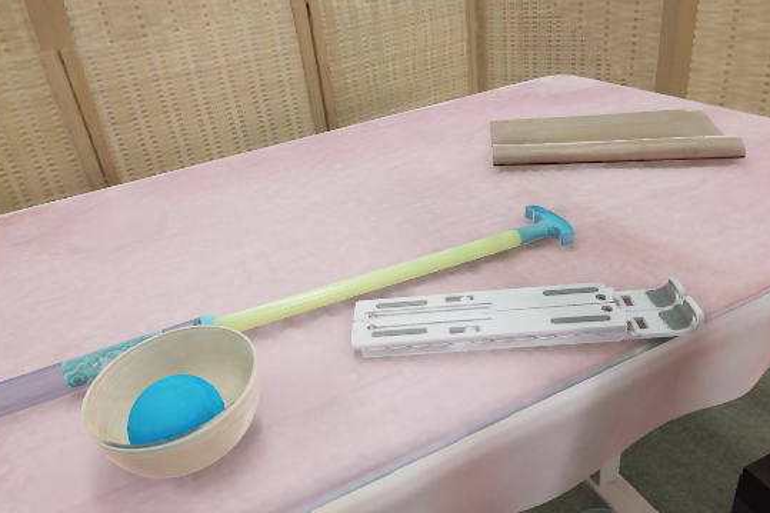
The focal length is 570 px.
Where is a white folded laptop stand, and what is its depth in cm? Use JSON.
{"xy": [550, 325], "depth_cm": 44.5}
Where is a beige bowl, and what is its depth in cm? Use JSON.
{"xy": [239, 382], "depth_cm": 42.7}
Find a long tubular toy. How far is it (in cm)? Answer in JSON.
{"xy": [19, 395], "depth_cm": 44.1}
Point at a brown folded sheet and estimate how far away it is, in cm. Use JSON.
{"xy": [540, 146], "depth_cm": 75.8}
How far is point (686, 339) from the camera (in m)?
0.458
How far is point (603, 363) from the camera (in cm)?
42.5
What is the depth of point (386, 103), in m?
1.415
